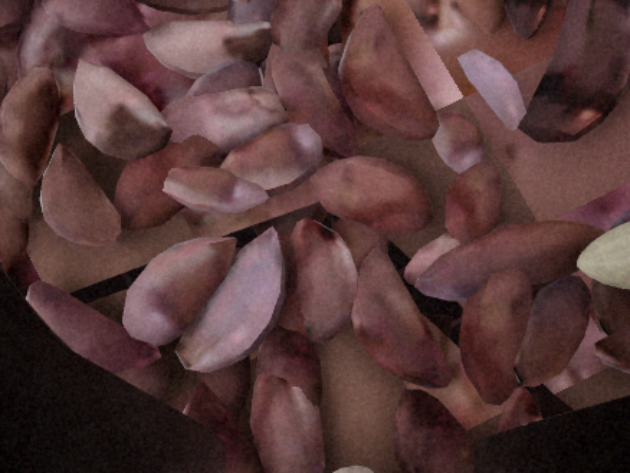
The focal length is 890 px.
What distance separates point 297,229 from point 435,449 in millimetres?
41

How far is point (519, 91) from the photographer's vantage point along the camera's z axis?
0.150 m

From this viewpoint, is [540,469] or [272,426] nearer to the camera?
[540,469]

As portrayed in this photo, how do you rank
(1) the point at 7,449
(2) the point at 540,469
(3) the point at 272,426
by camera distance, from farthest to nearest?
(3) the point at 272,426 → (2) the point at 540,469 → (1) the point at 7,449

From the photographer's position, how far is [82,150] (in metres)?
0.149

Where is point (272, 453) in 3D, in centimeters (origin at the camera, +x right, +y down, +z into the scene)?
(-0.6, 3.3, 13.4)

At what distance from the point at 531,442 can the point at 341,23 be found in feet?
0.302

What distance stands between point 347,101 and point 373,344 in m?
0.041

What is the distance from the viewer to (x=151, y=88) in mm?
152

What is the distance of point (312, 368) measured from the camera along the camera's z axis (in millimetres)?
139

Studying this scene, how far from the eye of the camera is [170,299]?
13.6cm

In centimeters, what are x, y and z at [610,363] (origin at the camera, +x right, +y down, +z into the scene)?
(4.6, 2.0, 13.9)

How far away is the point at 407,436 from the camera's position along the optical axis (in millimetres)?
136

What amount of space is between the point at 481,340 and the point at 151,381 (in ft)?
0.169

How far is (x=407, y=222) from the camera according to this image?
0.144 meters

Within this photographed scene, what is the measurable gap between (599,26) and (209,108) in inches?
2.59

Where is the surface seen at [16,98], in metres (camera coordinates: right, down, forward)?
(-0.048, -0.022, 0.142)

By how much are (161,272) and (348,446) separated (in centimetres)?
4.0

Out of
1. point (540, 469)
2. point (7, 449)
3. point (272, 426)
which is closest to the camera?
point (7, 449)

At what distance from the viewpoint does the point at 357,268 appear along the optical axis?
0.468 ft

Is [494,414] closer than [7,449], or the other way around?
[7,449]

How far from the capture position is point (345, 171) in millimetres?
144

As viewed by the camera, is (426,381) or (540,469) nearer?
(540,469)
